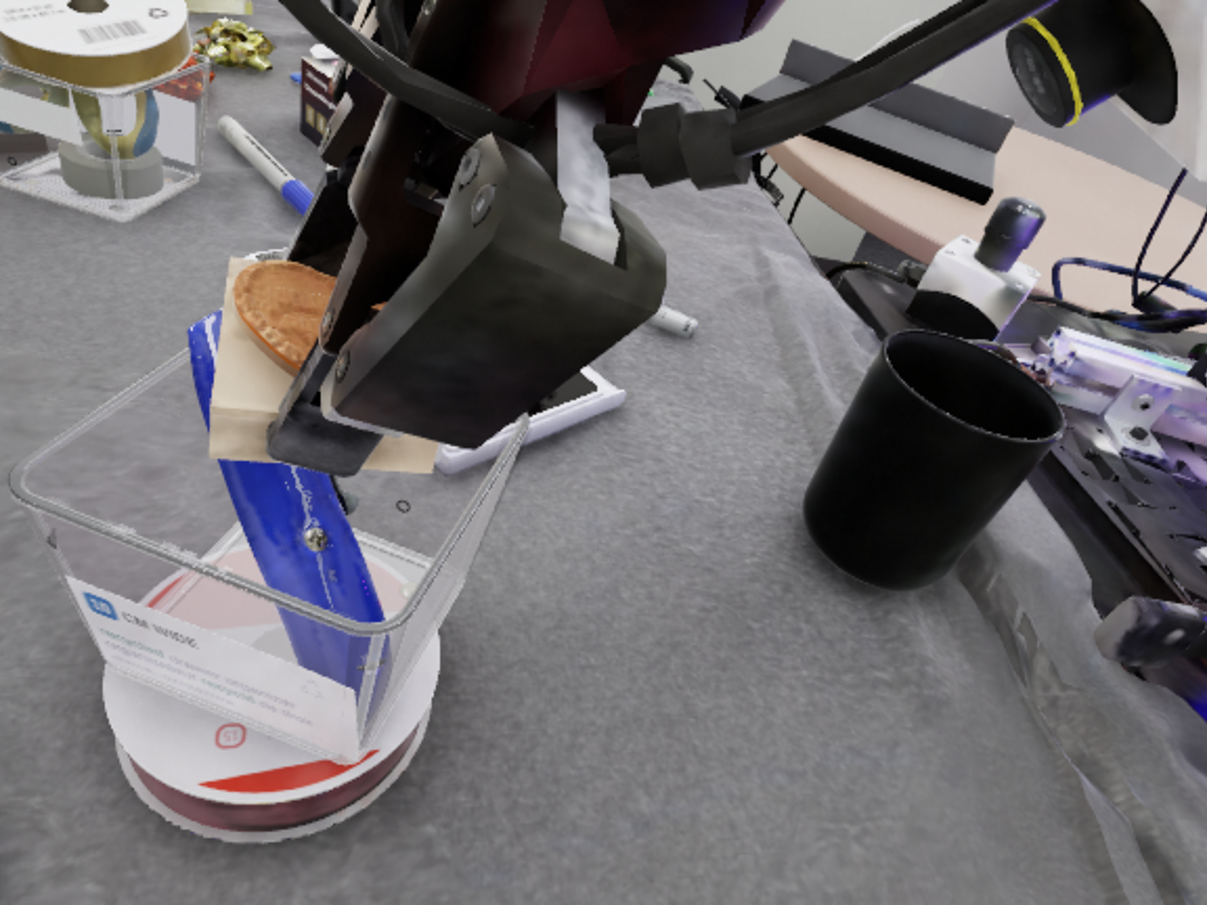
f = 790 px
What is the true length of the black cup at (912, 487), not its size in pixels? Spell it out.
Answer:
Thirteen centimetres.
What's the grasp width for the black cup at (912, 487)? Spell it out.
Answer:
Eight centimetres.
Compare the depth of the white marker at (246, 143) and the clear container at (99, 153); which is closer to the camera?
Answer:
The clear container.
